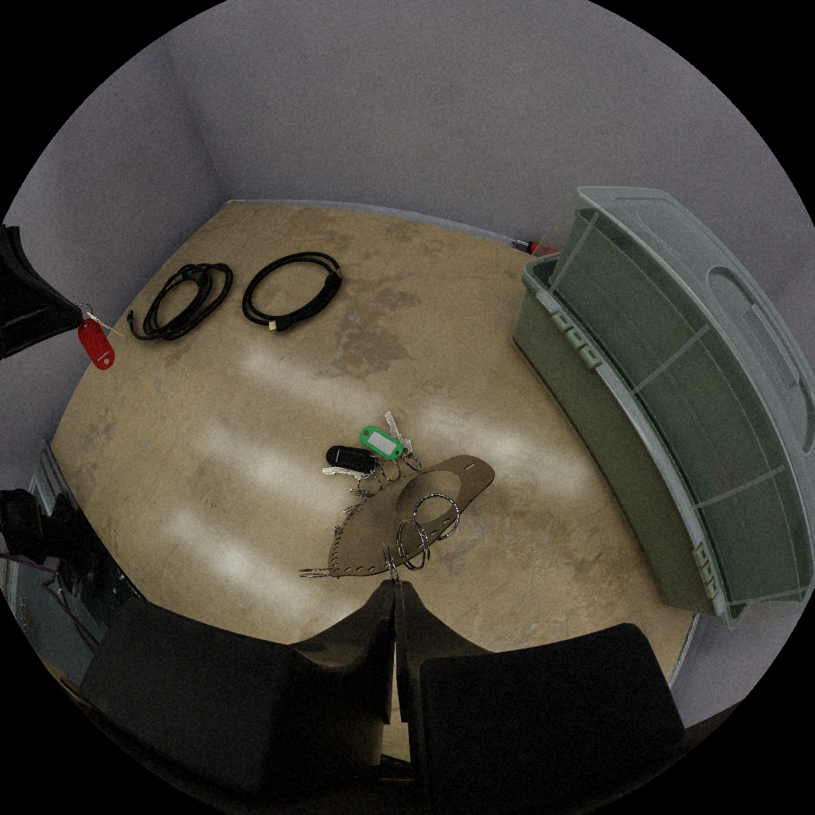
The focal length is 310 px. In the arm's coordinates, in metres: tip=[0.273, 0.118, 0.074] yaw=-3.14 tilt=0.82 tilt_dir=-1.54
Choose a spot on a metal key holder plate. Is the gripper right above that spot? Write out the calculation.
Metal key holder plate: at (370, 539)
Spot straight below the gripper: (407, 549)
Error right in the picture ≈ -0.019 m
Error up in the picture ≈ 0.012 m
Picture right, in the arm's axes = (cos(yaw), sin(yaw)) = (cos(-3.14), sin(-3.14)) = (-1.000, -0.002)
Picture up, in the arm's axes = (-sin(yaw), cos(yaw)) = (0.002, -1.000)
Move = error right × picture right + error up × picture up = -0.019 × (-1.000, -0.002) + 0.012 × (0.002, -1.000) = (0.019, -0.012) m
Target = tip + move = (0.273, 0.118) + (0.019, -0.012) = (0.292, 0.106) m
Length of the move = √(0.019² + (-0.012)²) = 0.022 m
Lined up (within 0.02 m)? 0.022 ≥ 0.02, so no
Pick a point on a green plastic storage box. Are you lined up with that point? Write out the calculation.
Green plastic storage box: at (625, 321)
Spot straight below the gripper: (407, 549)
Error right in the picture ≈ 0.163 m
Error up in the picture ≈ 0.146 m
Picture right, in the arm's axes = (cos(yaw), sin(yaw)) = (cos(-3.14), sin(-3.14)) = (-1.000, -0.002)
Picture up, in the arm's axes = (-sin(yaw), cos(yaw)) = (0.002, -1.000)
Move = error right × picture right + error up × picture up = 0.163 × (-1.000, -0.002) + 0.146 × (0.002, -1.000) = (-0.163, -0.146) m
Target = tip + move = (0.273, 0.118) + (-0.163, -0.146) = (0.110, -0.028) m
Length of the move = √((-0.163)² + (-0.146)²) = 0.219 m
Lined up (within 0.02 m)? 0.219 ≥ 0.02, so no
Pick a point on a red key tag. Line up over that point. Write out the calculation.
Red key tag: at (91, 338)
Spot straight below the gripper: (407, 549)
Error right in the picture ≈ -0.255 m
Error up in the picture ≈ 0.128 m
Picture right, in the arm's axes = (cos(yaw), sin(yaw)) = (cos(-3.14), sin(-3.14)) = (-1.000, -0.002)
Picture up, in the arm's axes = (-sin(yaw), cos(yaw)) = (0.002, -1.000)
Move = error right × picture right + error up × picture up = -0.255 × (-1.000, -0.002) + 0.128 × (0.002, -1.000) = (0.255, -0.127) m
Target = tip + move = (0.273, 0.118) + (0.255, -0.127) = (0.528, -0.009) m
Length of the move = √(0.255² + (-0.127)²) = 0.285 m
Lined up before the move (within 0.02 m)? 0.285 ≥ 0.02, so no
